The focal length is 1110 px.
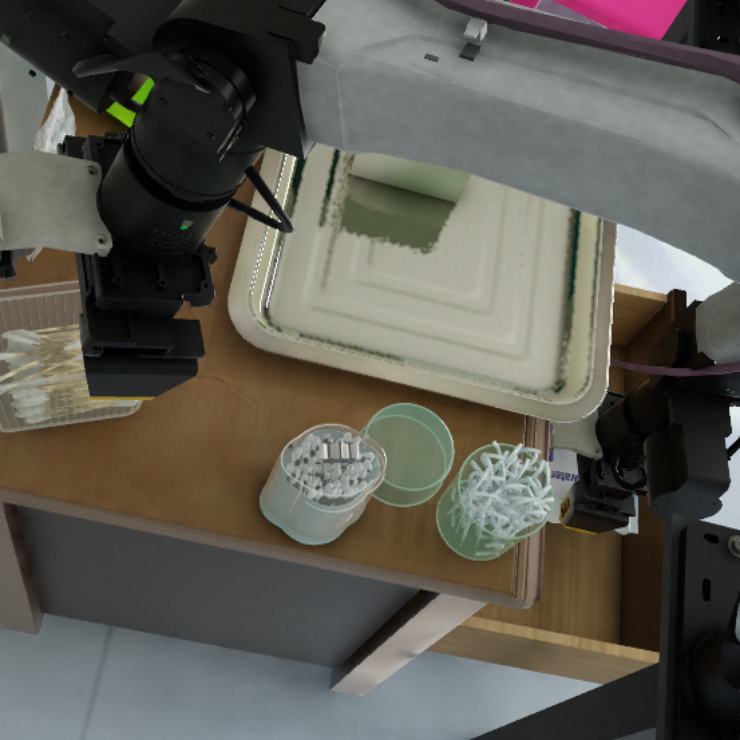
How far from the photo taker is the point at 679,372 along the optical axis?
0.887 metres

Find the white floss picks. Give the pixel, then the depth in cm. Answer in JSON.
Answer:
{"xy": [503, 503], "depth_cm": 67.9}

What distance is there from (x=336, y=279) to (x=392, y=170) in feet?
0.311

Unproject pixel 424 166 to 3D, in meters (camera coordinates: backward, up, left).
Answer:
(-0.802, 0.147, -0.040)

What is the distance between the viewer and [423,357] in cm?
77.6

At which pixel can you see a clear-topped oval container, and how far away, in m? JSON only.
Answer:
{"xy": [327, 491], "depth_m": 0.636}

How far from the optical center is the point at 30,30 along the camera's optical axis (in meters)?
0.456

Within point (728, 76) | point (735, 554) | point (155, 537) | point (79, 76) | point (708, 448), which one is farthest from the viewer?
point (708, 448)

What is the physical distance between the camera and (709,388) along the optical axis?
0.905m

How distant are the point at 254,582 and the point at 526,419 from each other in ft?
0.835

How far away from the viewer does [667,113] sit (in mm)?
354

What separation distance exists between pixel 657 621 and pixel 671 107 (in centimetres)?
79.5

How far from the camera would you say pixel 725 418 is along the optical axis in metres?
0.927

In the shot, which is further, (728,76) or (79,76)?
(79,76)

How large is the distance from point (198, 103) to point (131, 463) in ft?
1.149

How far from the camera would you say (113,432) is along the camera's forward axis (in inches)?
27.96

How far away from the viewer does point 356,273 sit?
2.603 feet

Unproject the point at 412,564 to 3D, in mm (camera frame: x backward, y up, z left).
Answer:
(-717, -122, -27)

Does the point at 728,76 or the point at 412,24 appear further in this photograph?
the point at 412,24
